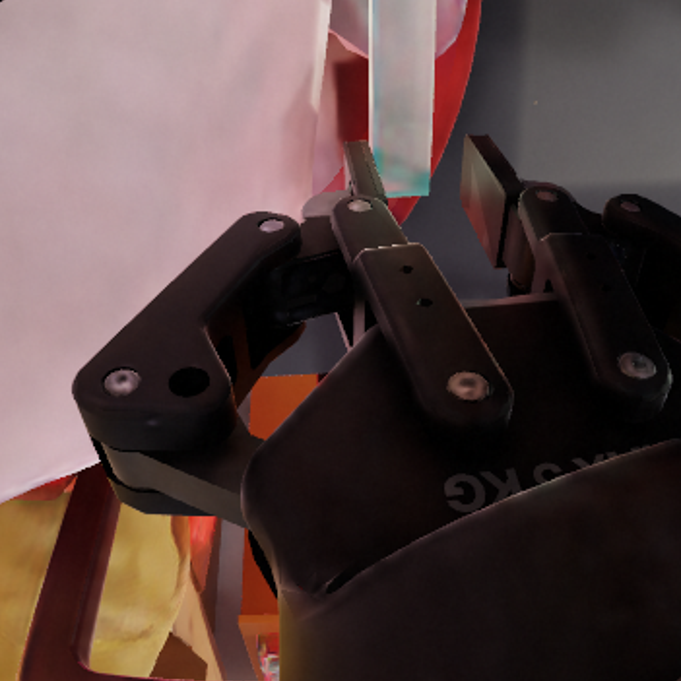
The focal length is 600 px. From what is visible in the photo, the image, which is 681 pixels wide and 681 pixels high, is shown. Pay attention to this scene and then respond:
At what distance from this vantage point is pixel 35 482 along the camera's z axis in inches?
6.05

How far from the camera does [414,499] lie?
0.071 m

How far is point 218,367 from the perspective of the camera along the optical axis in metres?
0.085

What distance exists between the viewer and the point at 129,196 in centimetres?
10.8

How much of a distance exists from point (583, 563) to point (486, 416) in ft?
0.113

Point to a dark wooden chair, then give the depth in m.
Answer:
(74,575), 0.251 m

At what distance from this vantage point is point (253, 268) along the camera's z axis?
106 millimetres

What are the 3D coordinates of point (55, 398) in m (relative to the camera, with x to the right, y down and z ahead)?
(-0.066, 0.016, 0.130)

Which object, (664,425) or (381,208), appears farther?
(381,208)

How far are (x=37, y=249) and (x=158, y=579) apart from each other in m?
0.386

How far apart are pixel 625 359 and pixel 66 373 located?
0.112 m

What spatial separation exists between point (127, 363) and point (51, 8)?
52 mm

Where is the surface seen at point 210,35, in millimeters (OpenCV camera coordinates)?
(-26, -60, 107)

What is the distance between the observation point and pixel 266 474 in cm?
7.5

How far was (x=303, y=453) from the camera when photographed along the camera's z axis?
0.077 meters

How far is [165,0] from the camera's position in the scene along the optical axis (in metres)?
0.088

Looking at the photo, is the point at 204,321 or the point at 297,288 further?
the point at 297,288

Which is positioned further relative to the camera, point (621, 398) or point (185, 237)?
point (185, 237)
